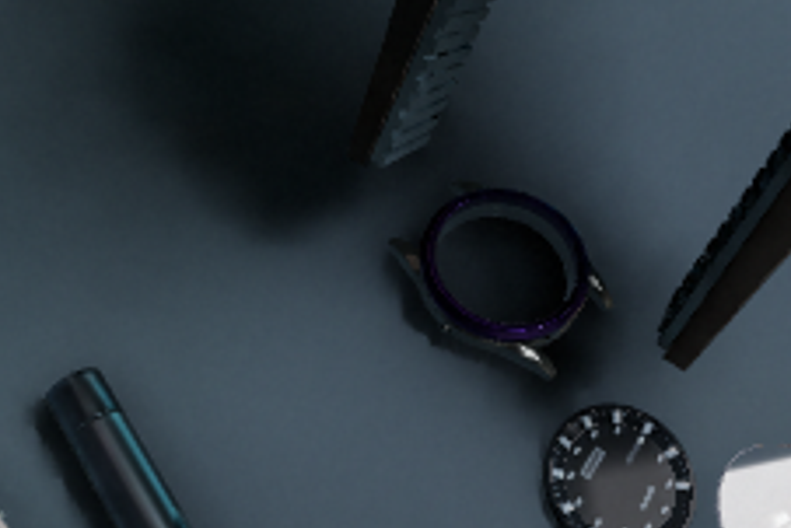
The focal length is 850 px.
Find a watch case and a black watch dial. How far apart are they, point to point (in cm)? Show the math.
Watch case: pixel (582, 274), depth ≈ 18.8 cm
Black watch dial: pixel (649, 501), depth ≈ 17.3 cm
Offset in the image plane ≈ 4.7 cm
Depth offset = 18.8 - 17.3 = 1.5 cm
Total distance = √(offset in the image plane² + depth offset²) = √(4.7² + 1.5²) = 4.9 cm
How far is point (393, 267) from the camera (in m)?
0.195
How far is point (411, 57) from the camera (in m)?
0.156
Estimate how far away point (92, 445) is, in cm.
15.4
